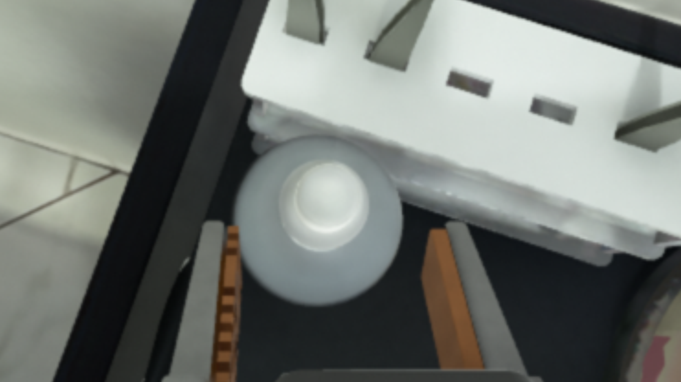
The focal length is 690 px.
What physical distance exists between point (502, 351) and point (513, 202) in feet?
0.339

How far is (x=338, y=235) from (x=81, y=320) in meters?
0.068

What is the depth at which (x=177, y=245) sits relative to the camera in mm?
201

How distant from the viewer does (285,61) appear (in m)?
0.174

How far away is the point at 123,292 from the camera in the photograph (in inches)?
6.52

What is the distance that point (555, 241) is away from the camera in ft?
0.808

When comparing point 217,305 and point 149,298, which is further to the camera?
point 149,298

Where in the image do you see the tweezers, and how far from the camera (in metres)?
[309,21], 0.162 metres

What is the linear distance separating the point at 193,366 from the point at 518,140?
0.341ft

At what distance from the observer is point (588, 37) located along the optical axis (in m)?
0.187

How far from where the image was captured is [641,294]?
0.245 meters

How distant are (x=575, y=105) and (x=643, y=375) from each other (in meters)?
0.095

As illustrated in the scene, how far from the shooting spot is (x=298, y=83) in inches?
6.82

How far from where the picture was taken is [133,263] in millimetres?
167

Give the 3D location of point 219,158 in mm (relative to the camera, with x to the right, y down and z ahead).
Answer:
(-41, -11, 229)

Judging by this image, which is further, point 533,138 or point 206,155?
point 206,155

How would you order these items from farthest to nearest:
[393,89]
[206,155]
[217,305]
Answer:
[206,155], [393,89], [217,305]

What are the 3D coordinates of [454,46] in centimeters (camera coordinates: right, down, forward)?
(2.8, -3.6, 17.8)
